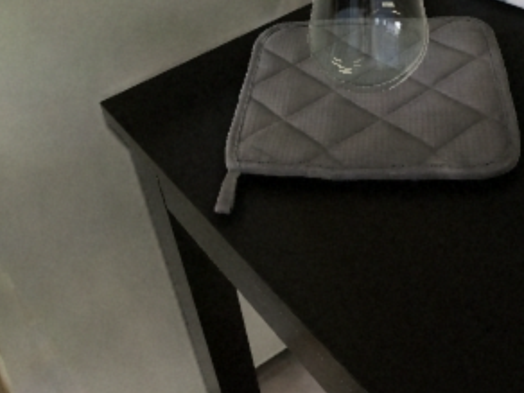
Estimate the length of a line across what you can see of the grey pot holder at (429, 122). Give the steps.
Real size ≈ 21.1 cm
Edges: (233, 121), (509, 84)
Size in pixels = sqrt((509 - 233)^2 + (121 - 84)^2) = 278 px
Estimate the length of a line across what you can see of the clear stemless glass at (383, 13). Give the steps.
Real size ≈ 8.0 cm
Edges: (312, 13), (424, 13)
Size in pixels = 424 - 312 = 112 px
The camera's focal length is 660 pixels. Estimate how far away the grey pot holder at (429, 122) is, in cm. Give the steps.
Distance from the camera = focal length * real size / size in pixels = 660 * 21.1 / 278 = 50.1 cm
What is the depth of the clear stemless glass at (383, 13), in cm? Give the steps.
Distance from the camera = focal length * real size / size in pixels = 660 * 8.0 / 112 = 47.1 cm
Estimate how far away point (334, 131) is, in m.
0.488
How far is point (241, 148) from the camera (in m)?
0.494
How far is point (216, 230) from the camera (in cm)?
44.7
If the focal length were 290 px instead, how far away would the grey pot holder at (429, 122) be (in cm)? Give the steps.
Distance from the camera = focal length * real size / size in pixels = 290 * 21.1 / 278 = 22.0 cm
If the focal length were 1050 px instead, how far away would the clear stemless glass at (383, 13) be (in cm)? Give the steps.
Distance from the camera = focal length * real size / size in pixels = 1050 * 8.0 / 112 = 75.0 cm
